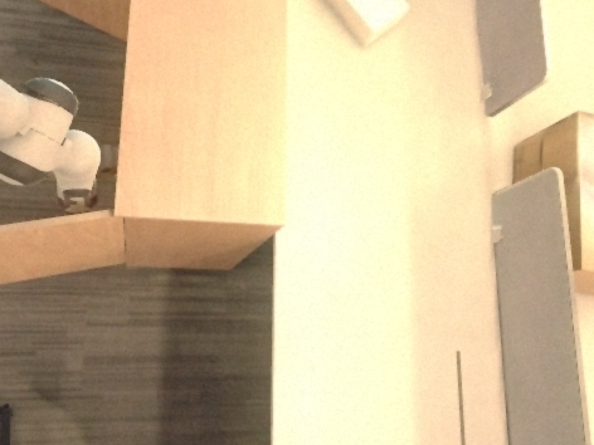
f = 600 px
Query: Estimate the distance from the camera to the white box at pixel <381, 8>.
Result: 5.9 ft
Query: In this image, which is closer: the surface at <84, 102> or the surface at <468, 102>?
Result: the surface at <468, 102>
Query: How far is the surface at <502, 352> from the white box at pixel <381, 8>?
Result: 3.5 ft
